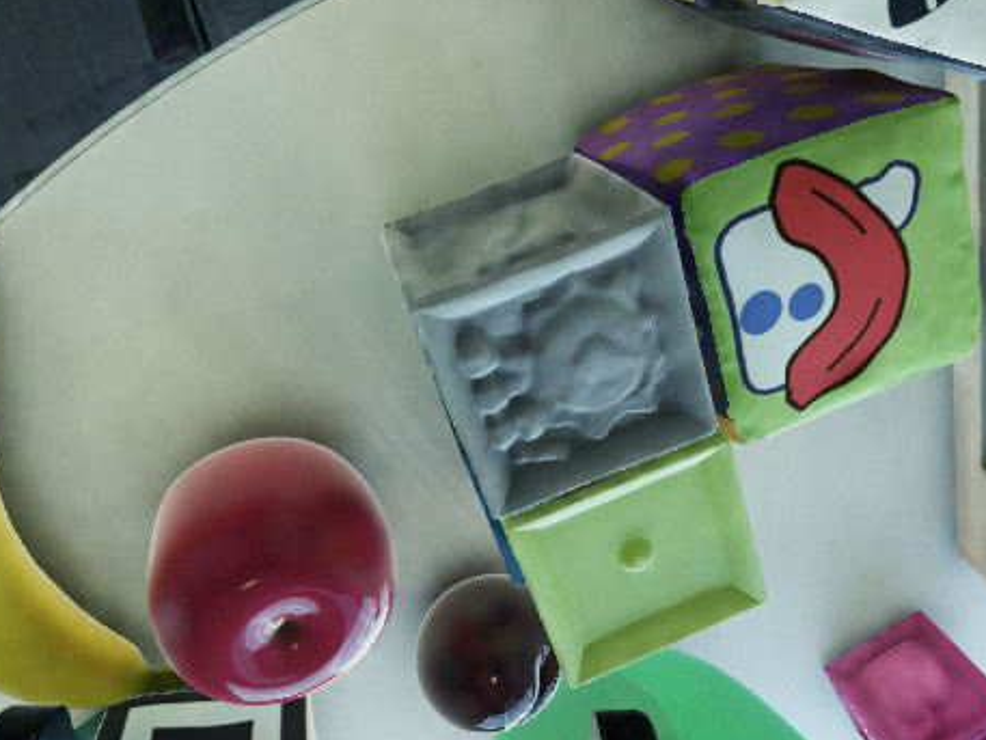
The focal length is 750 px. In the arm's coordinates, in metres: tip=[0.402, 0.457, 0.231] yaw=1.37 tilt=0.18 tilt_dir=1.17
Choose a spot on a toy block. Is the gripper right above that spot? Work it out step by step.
Toy block: at (685, 512)
Spot straight below the gripper: (320, 280)
Error right in the picture ~ 0.080 m
Error up in the picture ~ -0.023 m
Picture right, in the arm's axes = (cos(yaw), sin(yaw)) = (cos(1.37), sin(1.37)) = (0.199, 0.980)
Picture up, in the arm's axes = (-sin(yaw), cos(yaw)) = (-0.980, 0.199)
Move = error right * picture right + error up * picture up = 0.080 * (0.199, 0.980) + (-0.023) * (-0.980, 0.199) = (0.038, 0.074) m
Goal = tip + move = (0.402, 0.457) + (0.038, 0.074) = (0.440, 0.531) m
Distance to move = sqrt(0.038**2 + 0.074**2) = 0.083 m
Lined up (within 0.02 m)? 0.083 >= 0.02, so no
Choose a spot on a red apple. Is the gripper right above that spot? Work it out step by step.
Red apple: at (281, 570)
Spot straight below the gripper: (320, 280)
Error right in the picture ~ -0.015 m
Error up in the picture ~ -0.058 m
Picture right, in the arm's axes = (cos(yaw), sin(yaw)) = (cos(1.37), sin(1.37)) = (0.199, 0.980)
Picture up, in the arm's axes = (-sin(yaw), cos(yaw)) = (-0.980, 0.199)
Move = error right * picture right + error up * picture up = -0.015 * (0.199, 0.980) + (-0.058) * (-0.980, 0.199) = (0.054, -0.026) m
Goal = tip + move = (0.402, 0.457) + (0.054, -0.026) = (0.456, 0.431) m
Distance to move = sqrt(0.054**2 + (-0.026)**2) = 0.060 m
Lined up (within 0.02 m)? 0.060 >= 0.02, so no
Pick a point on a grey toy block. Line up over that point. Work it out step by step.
Grey toy block: at (555, 333)
Spot straight below the gripper: (320, 280)
Error right in the picture ~ 0.047 m
Error up in the picture ~ 0.026 m (as if seen from straight overhead; perspective puts the point's pixel below the landing spot)
Picture right, in the arm's axes = (cos(yaw), sin(yaw)) = (cos(1.37), sin(1.37)) = (0.199, 0.980)
Picture up, in the arm's axes = (-sin(yaw), cos(yaw)) = (-0.980, 0.199)
Move = error right * picture right + error up * picture up = 0.047 * (0.199, 0.980) + 0.026 * (-0.980, 0.199) = (-0.016, 0.051) m
Goal = tip + move = (0.402, 0.457) + (-0.016, 0.051) = (0.386, 0.508) m
Distance to move = sqrt((-0.016)**2 + 0.051**2) = 0.053 m
Lined up before the move (within 0.02 m)? 0.053 >= 0.02, so no
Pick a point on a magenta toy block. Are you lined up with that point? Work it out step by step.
Magenta toy block: at (928, 687)
Spot straight below the gripper: (320, 280)
Error right in the picture ~ 0.250 m
Error up in the picture ~ -0.197 m
Picture right, in the arm's axes = (cos(yaw), sin(yaw)) = (cos(1.37), sin(1.37)) = (0.199, 0.980)
Picture up, in the arm's axes = (-sin(yaw), cos(yaw)) = (-0.980, 0.199)
Move = error right * picture right + error up * picture up = 0.250 * (0.199, 0.980) + (-0.197) * (-0.980, 0.199) = (0.243, 0.206) m
Goal = tip + move = (0.402, 0.457) + (0.243, 0.206) = (0.645, 0.663) m
Distance to move = sqrt(0.243**2 + 0.206**2) = 0.319 m
Lined up (within 0.02 m)? 0.319 >= 0.02, so no
